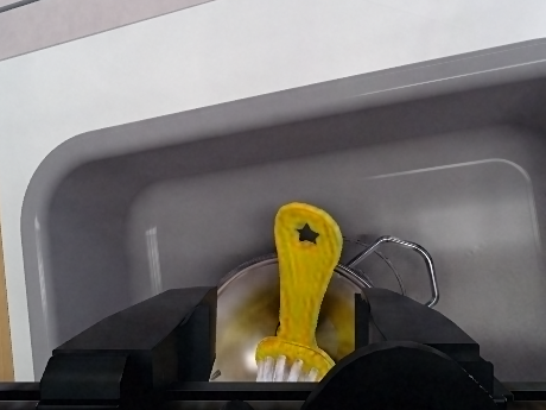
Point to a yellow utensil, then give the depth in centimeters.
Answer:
(312, 276), 17.1 centimeters

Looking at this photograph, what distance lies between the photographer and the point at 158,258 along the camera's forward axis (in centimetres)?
23.2

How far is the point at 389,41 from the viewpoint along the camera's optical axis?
0.475ft

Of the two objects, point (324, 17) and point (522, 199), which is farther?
point (522, 199)

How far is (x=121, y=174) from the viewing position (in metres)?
0.20

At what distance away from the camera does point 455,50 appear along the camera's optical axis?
13.8cm

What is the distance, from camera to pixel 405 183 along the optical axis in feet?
0.64

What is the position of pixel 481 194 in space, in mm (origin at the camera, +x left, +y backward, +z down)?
(-95, -184, -5)

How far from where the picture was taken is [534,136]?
16.9 cm

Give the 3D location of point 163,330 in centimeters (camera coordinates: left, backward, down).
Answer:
(1.9, -7.4, 2.2)

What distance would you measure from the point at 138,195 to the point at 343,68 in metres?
0.13

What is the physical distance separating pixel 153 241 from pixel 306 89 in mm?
131

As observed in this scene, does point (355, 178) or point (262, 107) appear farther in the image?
point (355, 178)

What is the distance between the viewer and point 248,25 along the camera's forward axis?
16.1 cm

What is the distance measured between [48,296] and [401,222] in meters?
0.16

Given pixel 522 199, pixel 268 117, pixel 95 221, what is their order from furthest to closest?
1. pixel 95 221
2. pixel 522 199
3. pixel 268 117

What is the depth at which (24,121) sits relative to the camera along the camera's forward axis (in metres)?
0.19

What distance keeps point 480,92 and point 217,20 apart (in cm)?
10.2
